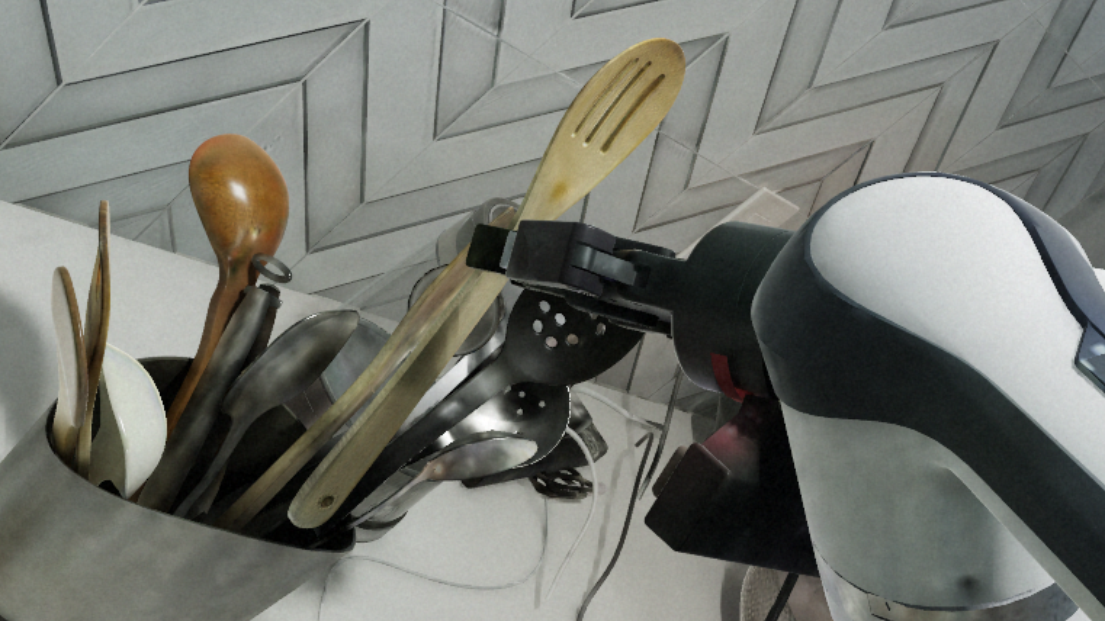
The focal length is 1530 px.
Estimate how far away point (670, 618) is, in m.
1.427
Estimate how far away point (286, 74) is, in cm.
108.8
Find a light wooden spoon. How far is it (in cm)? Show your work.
Location: (657, 73)
Endpoints: (509, 223), (677, 44)
Span in pixels = sqrt((677 - 509)^2 + (223 - 44)^2) = 245 px
True span: about 11.7 cm
Distance from the camera = focal length * true span / span in pixels = 1530 * 11.7 / 245 = 73.1 cm
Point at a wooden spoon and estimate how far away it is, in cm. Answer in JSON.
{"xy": [234, 187], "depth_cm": 81.4}
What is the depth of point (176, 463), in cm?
81.3
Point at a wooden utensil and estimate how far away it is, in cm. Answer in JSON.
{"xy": [270, 480], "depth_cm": 83.7}
